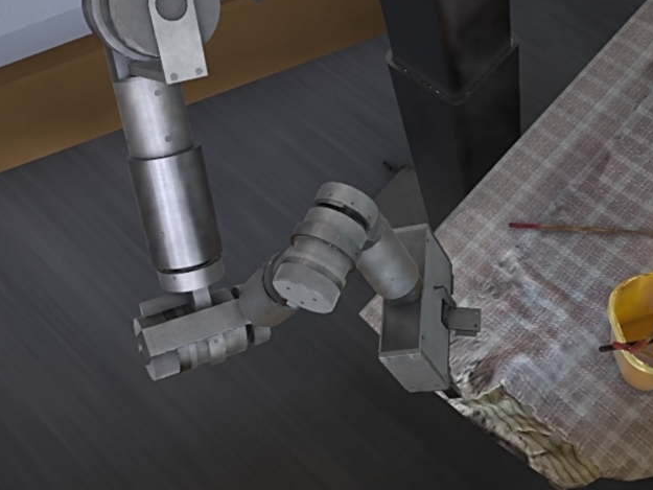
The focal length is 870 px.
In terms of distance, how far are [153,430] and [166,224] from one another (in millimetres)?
1193

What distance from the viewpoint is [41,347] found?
2.166 m

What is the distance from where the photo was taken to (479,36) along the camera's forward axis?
4.119 feet

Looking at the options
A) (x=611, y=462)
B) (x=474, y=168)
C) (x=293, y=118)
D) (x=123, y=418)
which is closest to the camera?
(x=611, y=462)

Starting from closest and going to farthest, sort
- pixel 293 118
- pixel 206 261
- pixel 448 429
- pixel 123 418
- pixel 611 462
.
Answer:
pixel 206 261 < pixel 611 462 < pixel 448 429 < pixel 123 418 < pixel 293 118

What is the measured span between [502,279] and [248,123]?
4.094 feet

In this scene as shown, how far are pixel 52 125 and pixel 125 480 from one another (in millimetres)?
926

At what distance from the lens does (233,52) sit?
2.212 m

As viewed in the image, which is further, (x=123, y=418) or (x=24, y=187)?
(x=24, y=187)

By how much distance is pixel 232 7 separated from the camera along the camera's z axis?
2070 millimetres

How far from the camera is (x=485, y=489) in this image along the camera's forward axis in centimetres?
181.2

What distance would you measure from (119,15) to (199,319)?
35.3cm

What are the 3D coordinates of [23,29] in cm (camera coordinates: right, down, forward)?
(-68.5, -48.7, 198.6)

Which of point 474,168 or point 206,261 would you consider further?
point 474,168

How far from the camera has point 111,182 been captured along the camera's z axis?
2.314 metres

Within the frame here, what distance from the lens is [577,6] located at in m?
2.222

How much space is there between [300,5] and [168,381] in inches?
37.70

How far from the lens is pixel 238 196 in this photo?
2.214m

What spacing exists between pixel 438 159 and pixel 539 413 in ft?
1.946

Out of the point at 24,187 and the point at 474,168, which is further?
the point at 24,187

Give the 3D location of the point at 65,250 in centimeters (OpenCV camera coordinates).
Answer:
(-67.2, 1.3, 226.2)

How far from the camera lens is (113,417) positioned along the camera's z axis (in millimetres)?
2053

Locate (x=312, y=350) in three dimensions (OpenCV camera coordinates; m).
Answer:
(-0.031, 0.243, 2.012)
